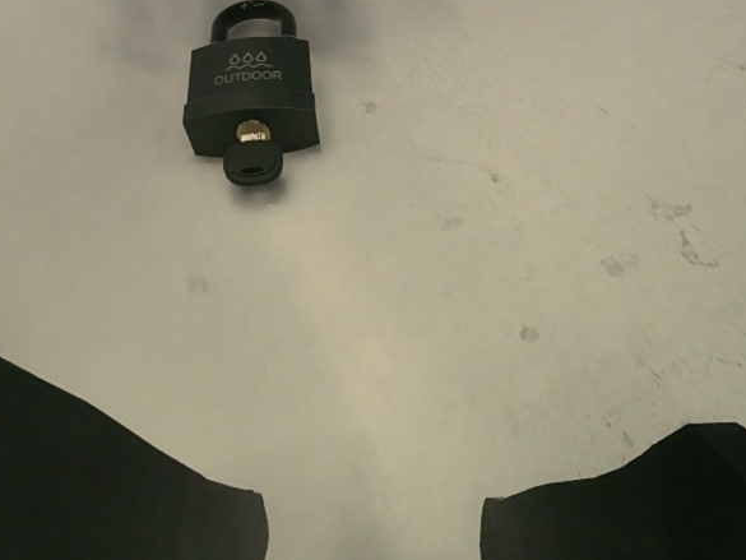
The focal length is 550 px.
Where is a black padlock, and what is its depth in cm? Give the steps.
Position in the image: (263, 98)
Opposite edges: (188, 85), (313, 71)
Size in the image = √((313 - 188)² + (85 - 71)²) = 126 px
Physical size ≈ 5.5 cm
Distance = focal length × physical size / size in the image = 550 × 5.5 / 126 = 24.0 cm
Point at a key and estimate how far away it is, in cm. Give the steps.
Position in the image: (256, 153)
Opposite edges: (223, 159), (283, 159)
Size in the image = 283 - 223 = 60 px
Physical size ≈ 2.5 cm
Distance = focal length × physical size / size in the image = 550 × 2.5 / 60 = 22.9 cm
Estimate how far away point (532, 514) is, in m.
0.074
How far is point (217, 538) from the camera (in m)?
0.077
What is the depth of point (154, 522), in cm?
5.8
